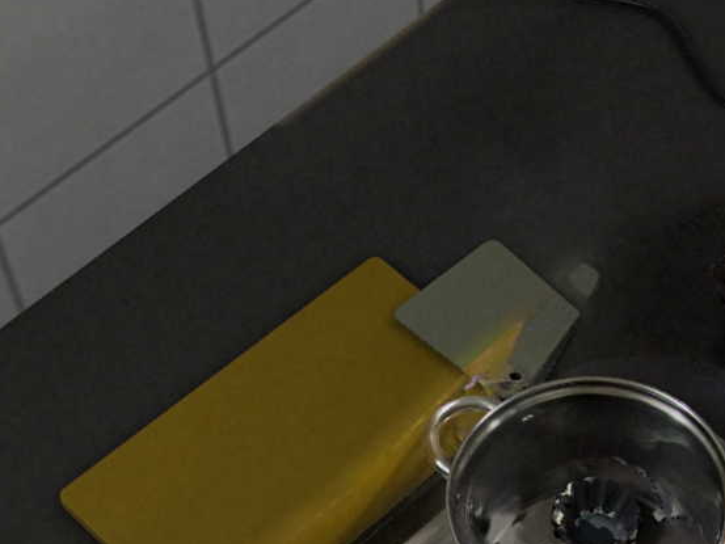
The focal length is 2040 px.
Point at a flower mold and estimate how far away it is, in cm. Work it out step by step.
Location: (598, 526)
Edges: (554, 509), (635, 519)
Size in the image = sqrt((635 - 554)^2 + (519 - 509)^2) = 82 px
Physical size: about 6.0 cm
Depth = focal length * physical size / size in the image = 2040 * 6.0 / 82 = 149.3 cm
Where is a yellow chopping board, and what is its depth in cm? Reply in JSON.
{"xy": [203, 500], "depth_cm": 159.5}
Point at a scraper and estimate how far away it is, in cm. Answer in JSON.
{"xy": [497, 294], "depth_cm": 168.8}
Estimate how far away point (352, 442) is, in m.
1.610
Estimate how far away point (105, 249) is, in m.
1.791
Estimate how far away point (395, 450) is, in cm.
160.0
